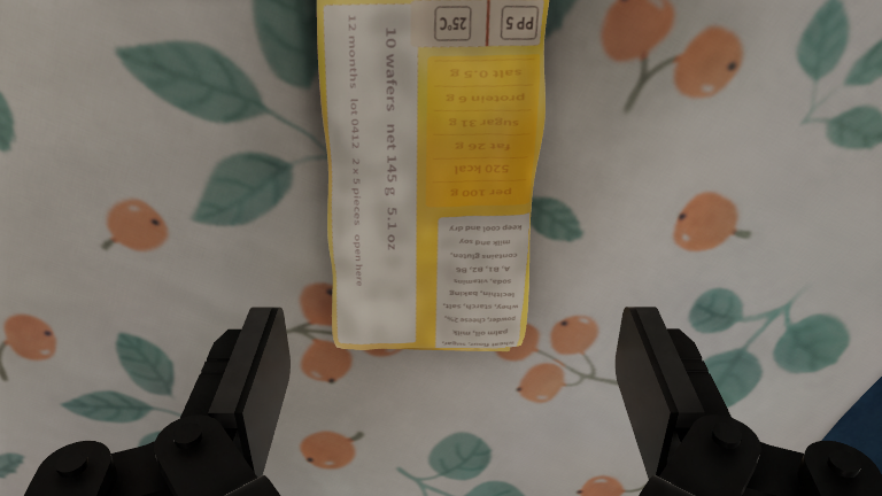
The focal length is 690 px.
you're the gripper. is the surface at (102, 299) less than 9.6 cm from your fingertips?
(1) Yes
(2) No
(2)
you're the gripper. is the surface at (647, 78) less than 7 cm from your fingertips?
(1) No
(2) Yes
(1)
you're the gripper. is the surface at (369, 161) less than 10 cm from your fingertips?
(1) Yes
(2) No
(1)
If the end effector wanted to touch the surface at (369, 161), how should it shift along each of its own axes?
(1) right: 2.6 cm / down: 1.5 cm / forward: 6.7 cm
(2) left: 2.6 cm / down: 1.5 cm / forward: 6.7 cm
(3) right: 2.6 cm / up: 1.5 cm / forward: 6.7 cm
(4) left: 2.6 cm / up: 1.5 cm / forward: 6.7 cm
(4)
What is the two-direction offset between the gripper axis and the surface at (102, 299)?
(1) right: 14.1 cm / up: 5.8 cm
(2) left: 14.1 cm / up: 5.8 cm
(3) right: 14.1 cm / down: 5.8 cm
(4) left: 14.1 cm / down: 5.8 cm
(4)
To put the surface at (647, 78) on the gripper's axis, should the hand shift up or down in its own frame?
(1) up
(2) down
(1)
